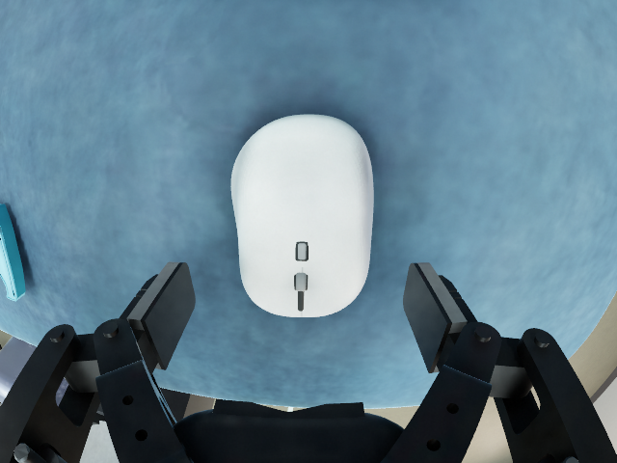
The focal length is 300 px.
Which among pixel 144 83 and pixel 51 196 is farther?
pixel 51 196

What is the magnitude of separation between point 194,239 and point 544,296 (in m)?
0.235

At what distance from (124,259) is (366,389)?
7.46 inches

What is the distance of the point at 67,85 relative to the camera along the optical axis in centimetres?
10.6

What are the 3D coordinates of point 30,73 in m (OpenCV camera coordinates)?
(-0.158, -0.090, 0.100)

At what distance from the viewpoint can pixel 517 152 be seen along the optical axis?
0.406 ft

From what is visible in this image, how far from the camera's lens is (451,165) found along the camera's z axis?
0.128 meters

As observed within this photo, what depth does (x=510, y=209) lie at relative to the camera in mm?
138

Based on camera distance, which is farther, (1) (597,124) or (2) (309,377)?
(2) (309,377)

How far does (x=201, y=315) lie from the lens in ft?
0.553

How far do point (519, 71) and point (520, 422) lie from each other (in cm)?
14.6

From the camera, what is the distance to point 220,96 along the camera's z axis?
11.5 cm

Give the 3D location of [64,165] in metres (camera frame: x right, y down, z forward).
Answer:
(-0.137, -0.037, 0.125)

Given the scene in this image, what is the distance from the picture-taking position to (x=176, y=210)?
0.138m

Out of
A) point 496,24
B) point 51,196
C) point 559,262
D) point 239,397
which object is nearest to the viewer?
point 496,24

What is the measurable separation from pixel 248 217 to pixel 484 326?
85 mm

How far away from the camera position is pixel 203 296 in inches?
6.37
